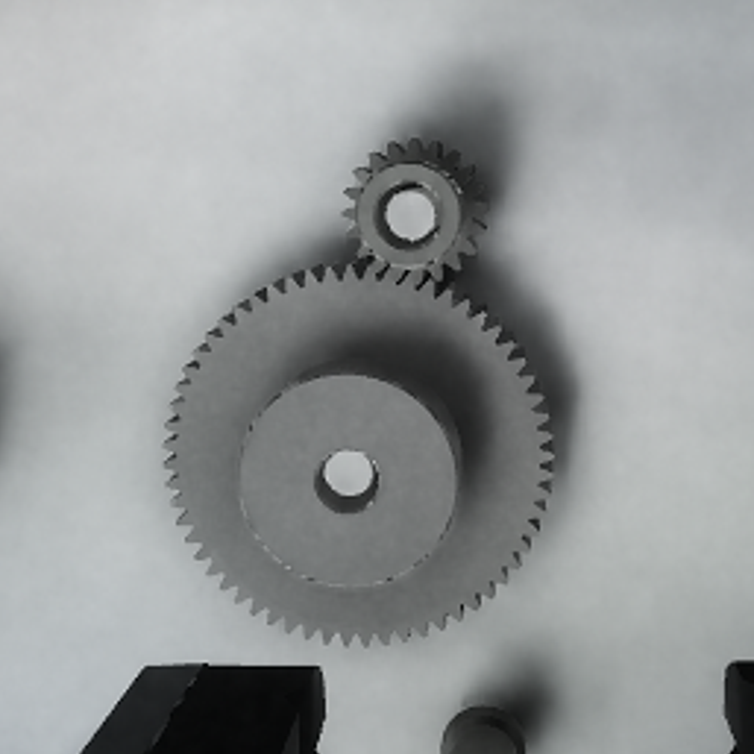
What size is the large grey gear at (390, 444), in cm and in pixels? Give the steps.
Physical span ≈ 6.2 cm
Edge pixels: (172, 507), (545, 401)
Span in pixels = √((545 − 172)² + (507 − 401)²) = 388 px
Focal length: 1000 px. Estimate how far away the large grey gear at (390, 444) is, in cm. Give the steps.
Depth = focal length × physical span ÷ span in pixels = 1000 × 6.2 ÷ 388 = 16.0 cm
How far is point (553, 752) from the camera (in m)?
0.176
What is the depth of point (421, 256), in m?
0.146
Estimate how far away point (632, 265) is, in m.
0.166
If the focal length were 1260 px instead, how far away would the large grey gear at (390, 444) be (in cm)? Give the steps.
Depth = focal length × physical span ÷ span in pixels = 1260 × 6.2 ÷ 388 = 20.1 cm
